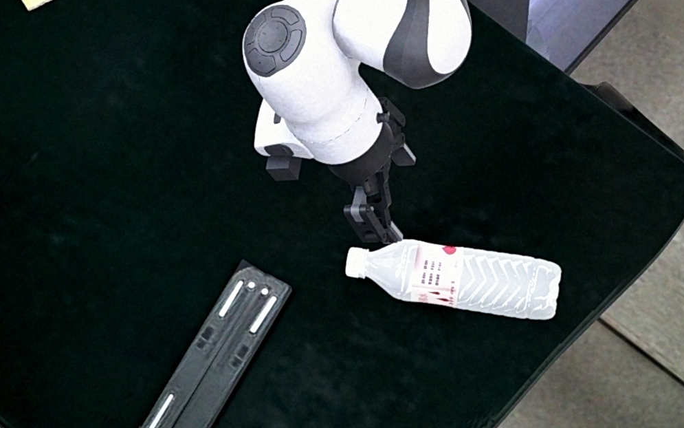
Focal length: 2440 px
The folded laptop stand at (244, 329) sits nine feet from the camera.
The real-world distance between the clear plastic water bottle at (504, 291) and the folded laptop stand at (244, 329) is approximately one foot.
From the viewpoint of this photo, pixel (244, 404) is nine feet away.
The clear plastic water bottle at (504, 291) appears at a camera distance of eight feet.
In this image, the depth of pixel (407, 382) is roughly nine feet.
